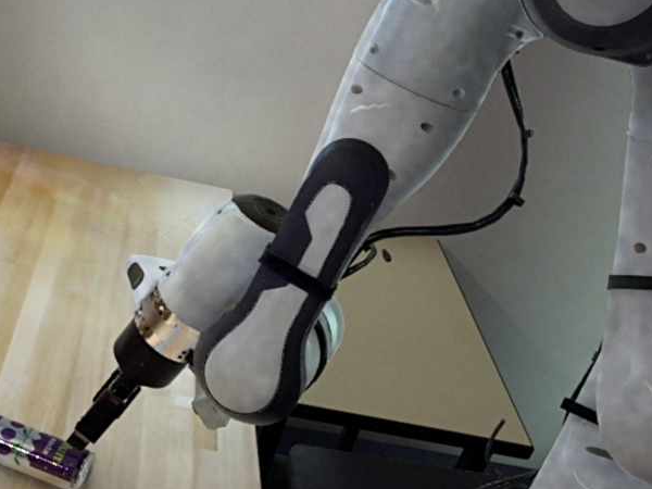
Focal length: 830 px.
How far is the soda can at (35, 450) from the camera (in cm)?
95.9
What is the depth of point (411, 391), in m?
1.35
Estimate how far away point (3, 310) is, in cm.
128.1
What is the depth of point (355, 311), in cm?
154.4
